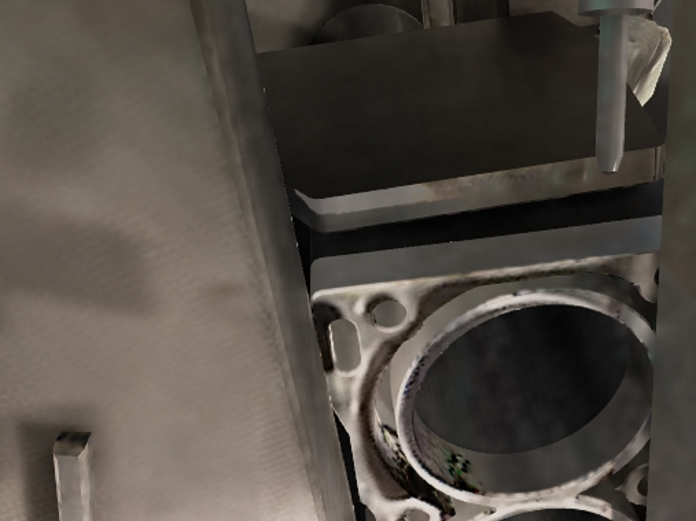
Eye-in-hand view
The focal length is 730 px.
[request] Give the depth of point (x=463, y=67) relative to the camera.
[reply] 35.7 centimeters
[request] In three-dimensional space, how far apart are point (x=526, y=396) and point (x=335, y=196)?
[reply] 13.0 centimeters
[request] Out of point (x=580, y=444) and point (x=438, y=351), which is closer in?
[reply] point (x=438, y=351)
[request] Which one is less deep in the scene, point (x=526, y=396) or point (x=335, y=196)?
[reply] point (x=335, y=196)
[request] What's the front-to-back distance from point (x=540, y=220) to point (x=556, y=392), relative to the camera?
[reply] 5.7 centimeters
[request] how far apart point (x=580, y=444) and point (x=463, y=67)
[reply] 18.8 centimeters
